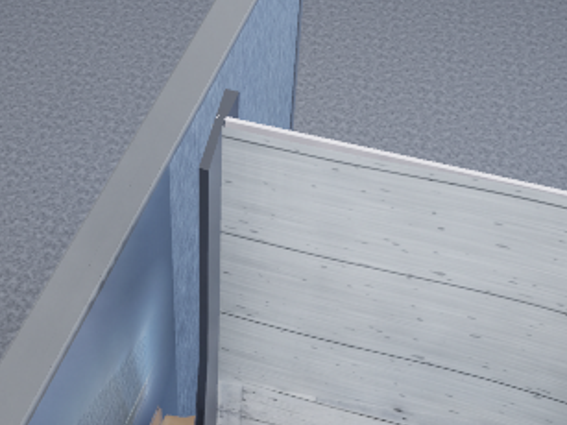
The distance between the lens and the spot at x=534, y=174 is 7.2 feet.
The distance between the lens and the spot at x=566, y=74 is 8.0 feet.
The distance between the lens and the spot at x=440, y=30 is 8.3 feet.
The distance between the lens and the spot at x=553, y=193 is 2.3 feet.
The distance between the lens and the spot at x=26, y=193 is 6.8 feet.
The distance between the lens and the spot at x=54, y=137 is 7.3 feet.
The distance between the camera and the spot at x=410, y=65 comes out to 8.0 feet.
